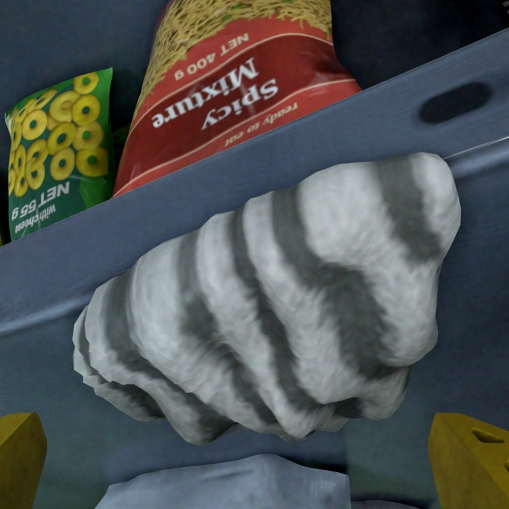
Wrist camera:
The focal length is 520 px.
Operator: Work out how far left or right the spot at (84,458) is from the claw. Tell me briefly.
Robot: 7.3 centimeters to the left or so.
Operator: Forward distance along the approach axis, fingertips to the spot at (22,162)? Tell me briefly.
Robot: About 37.9 centimeters, forward only.
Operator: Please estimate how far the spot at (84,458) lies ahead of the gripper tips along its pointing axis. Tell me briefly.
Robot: That'd be 6.5 centimeters.
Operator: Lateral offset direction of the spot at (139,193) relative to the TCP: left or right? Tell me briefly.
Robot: Looks like left.
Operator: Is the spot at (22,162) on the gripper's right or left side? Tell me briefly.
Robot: My answer: left.
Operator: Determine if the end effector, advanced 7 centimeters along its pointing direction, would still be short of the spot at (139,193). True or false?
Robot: false
